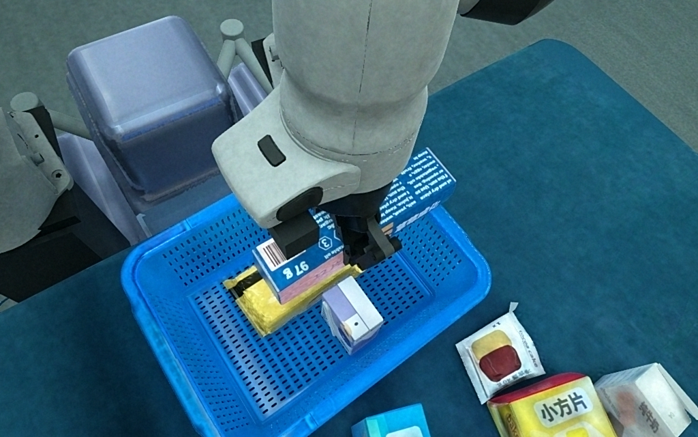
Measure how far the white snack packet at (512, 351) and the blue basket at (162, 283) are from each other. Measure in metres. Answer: Estimated: 0.433 m.
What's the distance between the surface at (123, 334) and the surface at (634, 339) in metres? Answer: Roughly 0.659 m.
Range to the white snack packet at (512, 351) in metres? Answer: Close to 0.578 m.
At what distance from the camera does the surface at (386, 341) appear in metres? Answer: It's 0.569 m away.
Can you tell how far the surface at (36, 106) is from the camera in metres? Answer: I'd estimate 0.917 m.
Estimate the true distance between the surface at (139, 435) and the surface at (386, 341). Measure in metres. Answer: Close to 0.302 m.
